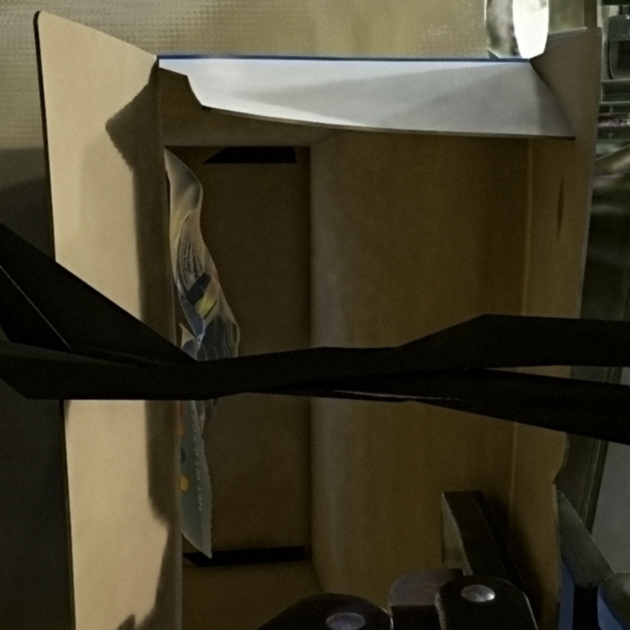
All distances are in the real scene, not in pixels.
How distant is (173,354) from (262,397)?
0.26 m

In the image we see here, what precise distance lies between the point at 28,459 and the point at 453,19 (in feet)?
1.74

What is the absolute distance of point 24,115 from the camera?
0.28 metres

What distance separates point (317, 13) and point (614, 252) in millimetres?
838

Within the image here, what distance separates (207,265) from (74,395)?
0.640 feet

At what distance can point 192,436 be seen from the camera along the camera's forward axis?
286 millimetres

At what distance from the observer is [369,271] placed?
9.63 inches

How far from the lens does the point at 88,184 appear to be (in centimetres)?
11.2

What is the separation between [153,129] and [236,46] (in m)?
0.28

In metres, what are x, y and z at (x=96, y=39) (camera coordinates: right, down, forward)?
(-0.027, -0.034, 0.113)

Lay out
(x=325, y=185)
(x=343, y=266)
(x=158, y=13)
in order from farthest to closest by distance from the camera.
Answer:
(x=158, y=13), (x=325, y=185), (x=343, y=266)

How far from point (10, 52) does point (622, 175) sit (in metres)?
1.04

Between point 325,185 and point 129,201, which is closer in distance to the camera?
point 129,201

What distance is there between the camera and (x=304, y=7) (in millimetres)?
459

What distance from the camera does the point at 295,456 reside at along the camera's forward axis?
1.210ft

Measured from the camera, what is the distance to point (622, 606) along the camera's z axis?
116 millimetres

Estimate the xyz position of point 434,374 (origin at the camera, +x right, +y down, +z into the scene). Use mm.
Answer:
(12, 6, 90)

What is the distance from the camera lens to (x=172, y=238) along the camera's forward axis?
282 mm

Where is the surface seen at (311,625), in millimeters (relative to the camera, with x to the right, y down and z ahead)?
(0, 38, 113)

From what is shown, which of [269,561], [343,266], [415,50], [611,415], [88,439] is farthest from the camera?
[415,50]

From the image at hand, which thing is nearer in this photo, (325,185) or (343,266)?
(343,266)

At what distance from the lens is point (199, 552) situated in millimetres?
367

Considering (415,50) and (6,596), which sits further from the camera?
(415,50)
